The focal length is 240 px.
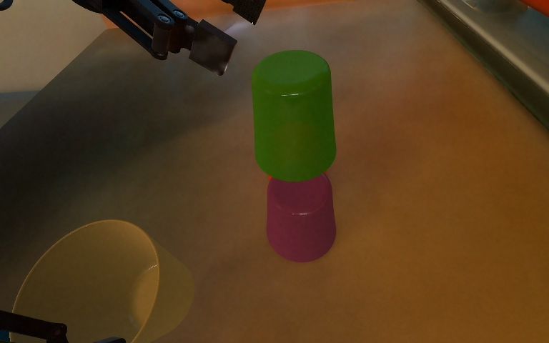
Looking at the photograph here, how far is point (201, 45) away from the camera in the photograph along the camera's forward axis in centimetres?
11.8

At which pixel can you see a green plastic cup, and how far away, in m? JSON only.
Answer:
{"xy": [305, 99], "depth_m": 0.161}

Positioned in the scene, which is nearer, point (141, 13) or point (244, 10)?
point (141, 13)

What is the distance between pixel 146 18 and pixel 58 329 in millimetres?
151

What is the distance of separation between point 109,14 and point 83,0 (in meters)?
0.015

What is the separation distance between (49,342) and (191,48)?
0.153m

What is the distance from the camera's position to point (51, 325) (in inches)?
4.44

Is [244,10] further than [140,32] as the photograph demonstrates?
Yes

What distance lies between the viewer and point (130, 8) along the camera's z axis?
0.115 m

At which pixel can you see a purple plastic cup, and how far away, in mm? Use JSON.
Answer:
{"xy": [307, 214], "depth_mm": 198}

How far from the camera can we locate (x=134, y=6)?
0.373 ft

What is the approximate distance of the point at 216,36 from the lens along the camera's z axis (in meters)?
0.114

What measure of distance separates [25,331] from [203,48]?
5.93 inches

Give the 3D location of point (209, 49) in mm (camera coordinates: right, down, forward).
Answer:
(-32, -59, 119)

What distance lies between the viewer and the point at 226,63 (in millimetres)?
125

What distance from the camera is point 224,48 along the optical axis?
0.385ft

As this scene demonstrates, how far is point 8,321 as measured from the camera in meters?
0.105

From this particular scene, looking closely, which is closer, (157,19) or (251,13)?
(157,19)

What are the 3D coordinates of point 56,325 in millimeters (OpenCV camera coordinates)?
(-102, 72, 114)
